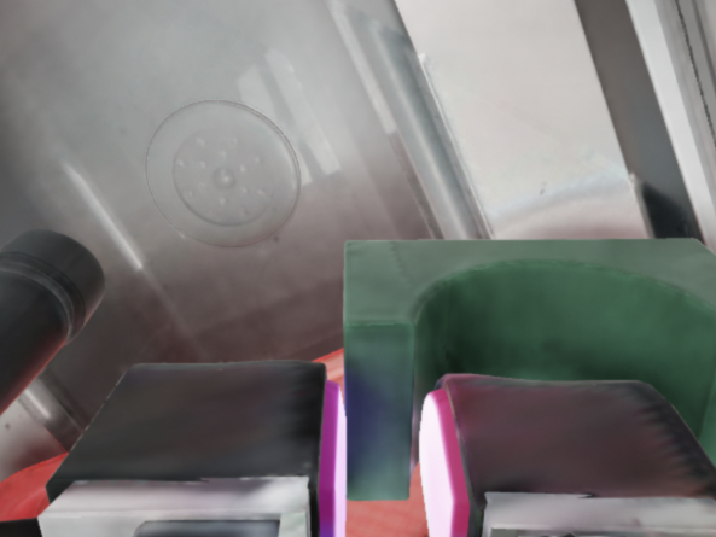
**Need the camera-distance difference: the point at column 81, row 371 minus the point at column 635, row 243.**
approx. 5.8 inches

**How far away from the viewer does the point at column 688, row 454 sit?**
approx. 2.9 inches

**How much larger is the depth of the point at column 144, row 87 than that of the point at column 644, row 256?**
approx. 5.9 inches

